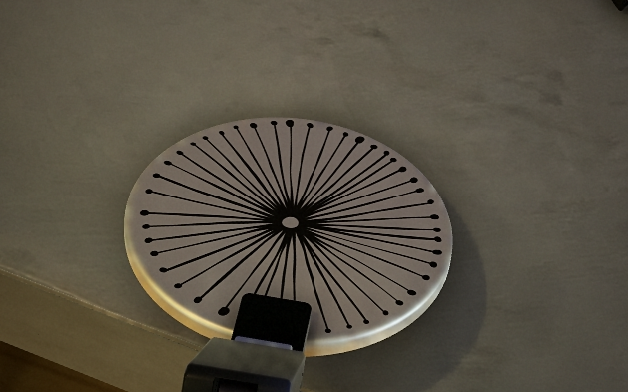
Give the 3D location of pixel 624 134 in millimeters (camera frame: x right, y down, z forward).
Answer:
(107, -21, 698)

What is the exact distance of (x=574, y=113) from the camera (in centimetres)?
70.1

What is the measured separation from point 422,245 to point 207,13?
0.434 ft

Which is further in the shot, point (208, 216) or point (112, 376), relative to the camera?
point (112, 376)

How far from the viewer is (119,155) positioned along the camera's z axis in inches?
27.27

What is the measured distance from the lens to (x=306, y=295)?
2.029ft

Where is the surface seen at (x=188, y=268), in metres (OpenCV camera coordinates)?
(-0.039, 0.022, 0.623)

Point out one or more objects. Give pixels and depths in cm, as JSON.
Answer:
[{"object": "white spoked disc", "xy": [375, 250], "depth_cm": 63.6}]

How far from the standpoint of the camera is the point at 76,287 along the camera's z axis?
2.205ft

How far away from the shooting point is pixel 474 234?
2.237ft

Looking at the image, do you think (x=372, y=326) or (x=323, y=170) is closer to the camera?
(x=372, y=326)

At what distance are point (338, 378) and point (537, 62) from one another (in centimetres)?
13.7

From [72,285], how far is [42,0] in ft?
0.360

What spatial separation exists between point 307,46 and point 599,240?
123 millimetres

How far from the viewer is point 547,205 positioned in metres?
0.687

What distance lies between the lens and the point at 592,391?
0.659 meters

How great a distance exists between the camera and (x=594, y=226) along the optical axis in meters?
0.684

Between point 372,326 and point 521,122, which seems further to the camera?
point 521,122
